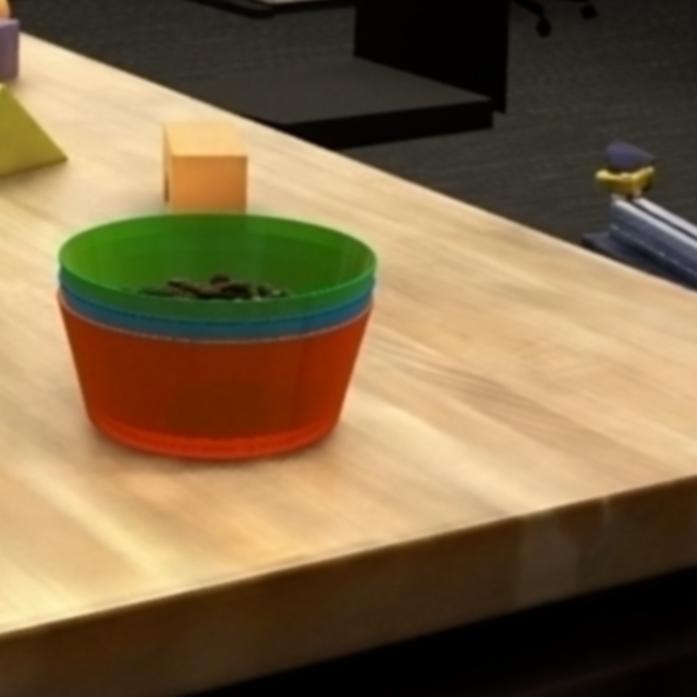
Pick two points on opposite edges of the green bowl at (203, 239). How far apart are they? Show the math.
Real span ≈ 11.9 cm
Edges: (60, 267), (376, 267)
Apparent span = 376 - 60 = 316 px
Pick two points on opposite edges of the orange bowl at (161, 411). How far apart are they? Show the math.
Real span ≈ 10.0 cm
Edges: (76, 370), (350, 377)
Apparent span = √((350 - 76)² + (377 - 370)²) = 274 px
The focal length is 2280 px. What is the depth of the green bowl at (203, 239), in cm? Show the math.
Distance from the camera = focal length · real span / apparent span = 2280 · 11.9 / 316 = 85.9 cm
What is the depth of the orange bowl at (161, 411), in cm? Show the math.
Distance from the camera = focal length · real span / apparent span = 2280 · 10.0 / 274 = 83.2 cm
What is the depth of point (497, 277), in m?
1.06
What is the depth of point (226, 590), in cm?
72.0
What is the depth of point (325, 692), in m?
0.77
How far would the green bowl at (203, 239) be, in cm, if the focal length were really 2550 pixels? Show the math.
Distance from the camera = focal length · real span / apparent span = 2550 · 11.9 / 316 = 96.0 cm
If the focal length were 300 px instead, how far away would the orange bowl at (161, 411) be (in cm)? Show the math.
Distance from the camera = focal length · real span / apparent span = 300 · 10.0 / 274 = 10.9 cm
